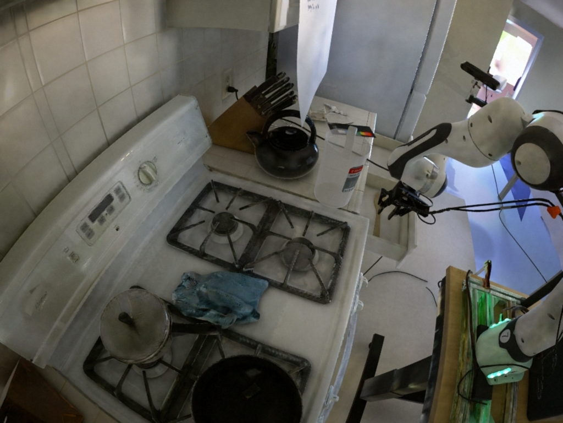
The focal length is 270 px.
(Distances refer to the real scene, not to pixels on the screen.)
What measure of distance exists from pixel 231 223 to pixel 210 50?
1.947 ft

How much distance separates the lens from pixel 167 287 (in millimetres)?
596

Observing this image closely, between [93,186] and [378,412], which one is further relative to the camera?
[378,412]

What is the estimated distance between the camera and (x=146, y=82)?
586mm

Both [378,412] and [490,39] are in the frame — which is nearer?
[378,412]

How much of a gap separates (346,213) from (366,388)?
0.93 m

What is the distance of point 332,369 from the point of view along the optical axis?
1.624 feet

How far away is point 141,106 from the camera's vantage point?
0.61 meters

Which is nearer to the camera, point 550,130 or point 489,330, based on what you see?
point 550,130

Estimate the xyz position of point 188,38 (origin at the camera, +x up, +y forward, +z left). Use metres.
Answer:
(0.517, 0.660, 0.277)

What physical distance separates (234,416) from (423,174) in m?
0.71

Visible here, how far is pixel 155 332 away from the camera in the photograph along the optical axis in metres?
0.43

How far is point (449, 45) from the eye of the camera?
4.931 feet

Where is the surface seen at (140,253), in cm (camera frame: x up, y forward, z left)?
(-11.0, 64.6, 37.5)

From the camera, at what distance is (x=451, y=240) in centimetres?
197.9

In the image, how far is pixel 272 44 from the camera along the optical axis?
1.29m

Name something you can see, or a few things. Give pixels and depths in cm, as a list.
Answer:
- burner grate [337, 264]: 67.1 cm
- stove grate [255, 233]: 71.6 cm
- black kettle [274, 155]: 80.6 cm
- clear plastic pitcher [340, 144]: 76.6 cm
- oven door handle [352, 323]: 72.4 cm
- blue cloth [209, 297]: 53.9 cm

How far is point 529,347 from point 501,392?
0.863ft
